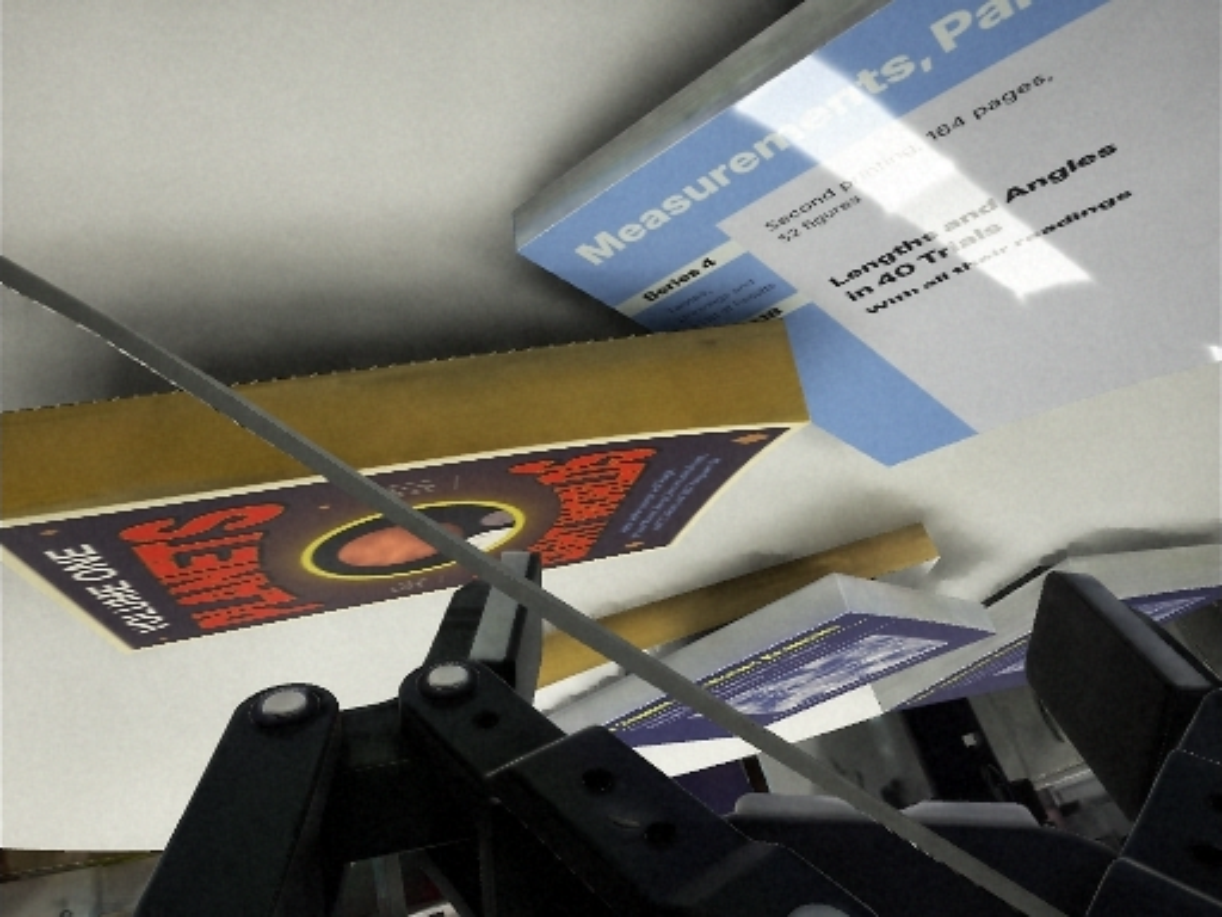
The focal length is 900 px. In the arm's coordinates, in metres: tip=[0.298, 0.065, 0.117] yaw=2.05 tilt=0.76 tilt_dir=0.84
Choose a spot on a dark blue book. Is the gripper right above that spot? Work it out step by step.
Dark blue book: pixel (834, 655)
Going straight down, the gripper lands at: (635, 246)
Gap right in the picture ≈ 0.116 m
Gap up in the picture ≈ -0.317 m
Picture right, in the arm's axes = (cos(yaw), sin(yaw)) = (cos(2.05), sin(2.05)) = (-0.461, 0.887)
Picture up, in the arm's axes = (-sin(yaw), cos(yaw)) = (-0.887, -0.461)
Move = gap right × picture right + gap up × picture up = 0.116 × (-0.461, 0.887) + (-0.317) × (-0.887, -0.461) = (0.228, 0.249) m
New position = tip + move = (0.298, 0.065) + (0.228, 0.249) = (0.526, 0.314) m
Length of the move = √(0.228² + 0.249²) = 0.338 m
Lined up (within 0.02 m)? 0.338 ≥ 0.02, so no
